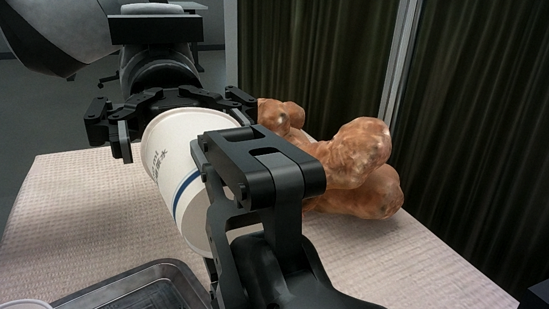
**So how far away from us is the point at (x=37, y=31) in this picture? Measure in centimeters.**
37.4 cm.

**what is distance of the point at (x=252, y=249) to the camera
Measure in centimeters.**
11.2 cm.

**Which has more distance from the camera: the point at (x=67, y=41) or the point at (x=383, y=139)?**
The point at (x=383, y=139).

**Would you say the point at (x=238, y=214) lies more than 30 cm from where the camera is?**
Nope.

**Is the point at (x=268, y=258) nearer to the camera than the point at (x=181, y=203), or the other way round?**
The point at (x=268, y=258).

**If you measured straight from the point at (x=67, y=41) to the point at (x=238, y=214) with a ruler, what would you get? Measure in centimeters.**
36.3 cm.

